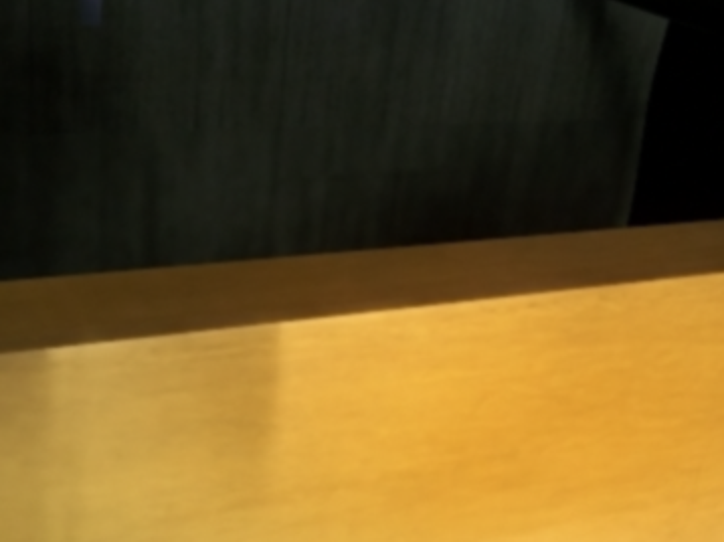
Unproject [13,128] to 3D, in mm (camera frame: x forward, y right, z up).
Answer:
(1024, -325, 133)

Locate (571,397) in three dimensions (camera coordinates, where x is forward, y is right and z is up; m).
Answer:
(0.237, 0.045, -0.027)

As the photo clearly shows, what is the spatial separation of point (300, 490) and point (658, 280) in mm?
88

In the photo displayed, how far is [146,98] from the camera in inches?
42.01

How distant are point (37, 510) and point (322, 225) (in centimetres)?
102.4

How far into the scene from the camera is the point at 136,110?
1.068 metres

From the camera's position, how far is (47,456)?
0.188 m

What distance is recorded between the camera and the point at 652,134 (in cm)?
133.1

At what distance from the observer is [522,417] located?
233 mm

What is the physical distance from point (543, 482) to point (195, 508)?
0.082 meters

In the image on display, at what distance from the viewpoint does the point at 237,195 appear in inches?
45.34

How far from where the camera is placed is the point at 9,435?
18.3 centimetres

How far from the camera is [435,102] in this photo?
1208 mm

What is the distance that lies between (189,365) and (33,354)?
2.7cm

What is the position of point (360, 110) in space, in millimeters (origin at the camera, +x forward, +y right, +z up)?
(1172, -1, 171)

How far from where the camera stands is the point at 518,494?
0.796ft
